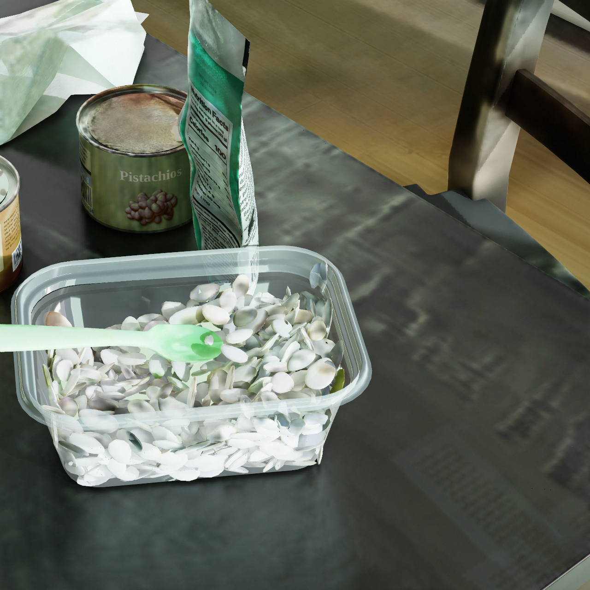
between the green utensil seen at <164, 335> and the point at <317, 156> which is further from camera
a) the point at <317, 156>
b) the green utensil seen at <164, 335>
a

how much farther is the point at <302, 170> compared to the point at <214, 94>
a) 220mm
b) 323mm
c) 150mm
a

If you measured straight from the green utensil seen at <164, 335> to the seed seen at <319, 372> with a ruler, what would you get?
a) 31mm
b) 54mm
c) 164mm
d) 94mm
d

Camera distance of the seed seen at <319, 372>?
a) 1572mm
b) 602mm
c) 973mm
c

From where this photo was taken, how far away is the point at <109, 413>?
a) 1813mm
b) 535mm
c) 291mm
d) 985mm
d

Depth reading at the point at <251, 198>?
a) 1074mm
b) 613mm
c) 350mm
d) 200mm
a

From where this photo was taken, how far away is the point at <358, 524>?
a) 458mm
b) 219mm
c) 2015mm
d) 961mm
d

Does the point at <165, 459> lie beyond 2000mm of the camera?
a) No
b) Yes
a

